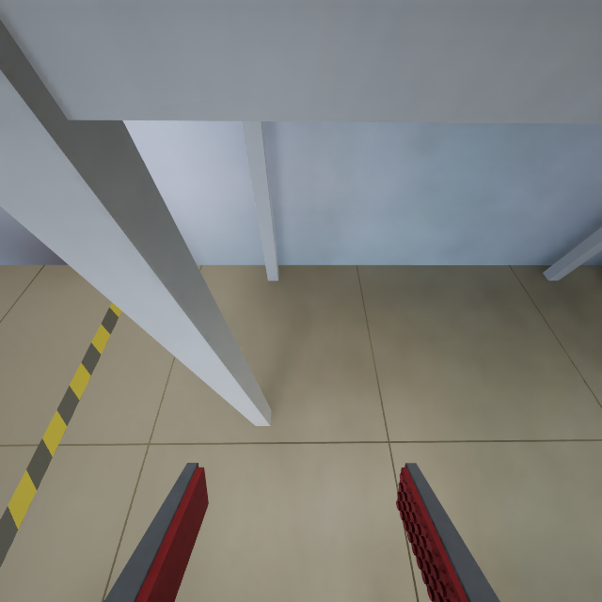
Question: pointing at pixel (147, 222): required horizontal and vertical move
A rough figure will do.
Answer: Left by 7 centimetres; up by 11 centimetres

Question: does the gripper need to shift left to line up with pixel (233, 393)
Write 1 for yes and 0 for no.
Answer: 1

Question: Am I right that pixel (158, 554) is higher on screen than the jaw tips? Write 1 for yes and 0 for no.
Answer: 0

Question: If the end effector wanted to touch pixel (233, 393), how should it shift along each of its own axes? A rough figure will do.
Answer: Left by 9 centimetres; down by 10 centimetres; forward by 19 centimetres

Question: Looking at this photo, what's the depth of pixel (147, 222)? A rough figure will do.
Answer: 11 centimetres

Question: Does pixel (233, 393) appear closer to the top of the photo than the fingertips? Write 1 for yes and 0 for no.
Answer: 1

